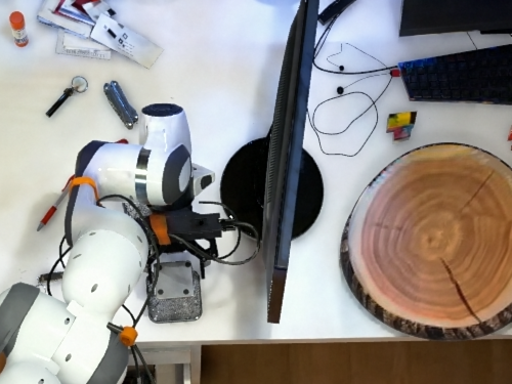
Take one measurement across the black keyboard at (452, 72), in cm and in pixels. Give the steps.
Actual span: about 9.8 cm
Endpoints: (452, 53), (452, 103)
Span in pixels = 103 - 53 = 50 px
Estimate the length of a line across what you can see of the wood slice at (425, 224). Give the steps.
Actual span: about 36.4 cm
Endpoints: (425, 144), (425, 338)
Span in pixels = 338 - 144 = 194 px
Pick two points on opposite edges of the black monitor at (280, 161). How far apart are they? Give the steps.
Actual span: about 16.3 cm
Endpoints: (227, 163), (315, 161)
Span in pixels = sqrt((315 - 227)^2 + (163 - 161)^2) = 88 px
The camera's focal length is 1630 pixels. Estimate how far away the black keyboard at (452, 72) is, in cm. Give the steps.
Depth = focal length * actual span / span in pixels = 1630 * 9.8 / 50 = 319.5 cm
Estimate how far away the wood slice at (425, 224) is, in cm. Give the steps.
Depth = focal length * actual span / span in pixels = 1630 * 36.4 / 194 = 305.8 cm
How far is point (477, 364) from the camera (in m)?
3.677
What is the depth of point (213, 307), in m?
2.953
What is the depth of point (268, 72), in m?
3.092
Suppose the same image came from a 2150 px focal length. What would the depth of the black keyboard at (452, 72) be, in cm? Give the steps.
Depth = focal length * actual span / span in pixels = 2150 * 9.8 / 50 = 421.4 cm
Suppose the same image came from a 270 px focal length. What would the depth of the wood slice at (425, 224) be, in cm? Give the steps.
Depth = focal length * actual span / span in pixels = 270 * 36.4 / 194 = 50.7 cm
